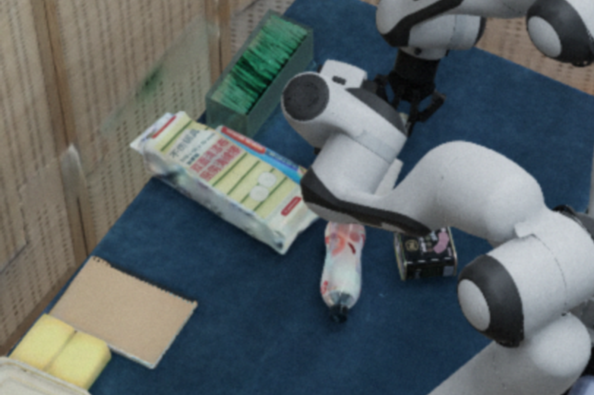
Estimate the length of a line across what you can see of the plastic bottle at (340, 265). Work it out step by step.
Actual span ≈ 6.2 cm
Opposite edges: (324, 264), (361, 267)
Span in the image = sqrt((361 - 324)^2 + (267 - 264)^2) = 37 px
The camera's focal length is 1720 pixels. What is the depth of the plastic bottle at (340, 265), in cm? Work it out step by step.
Depth = focal length * actual span / span in the image = 1720 * 6.2 / 37 = 288.2 cm
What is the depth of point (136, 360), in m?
2.828
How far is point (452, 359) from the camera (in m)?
2.871
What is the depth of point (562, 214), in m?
2.162
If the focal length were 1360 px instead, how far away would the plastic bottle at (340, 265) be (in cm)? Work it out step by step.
Depth = focal length * actual span / span in the image = 1360 * 6.2 / 37 = 227.9 cm
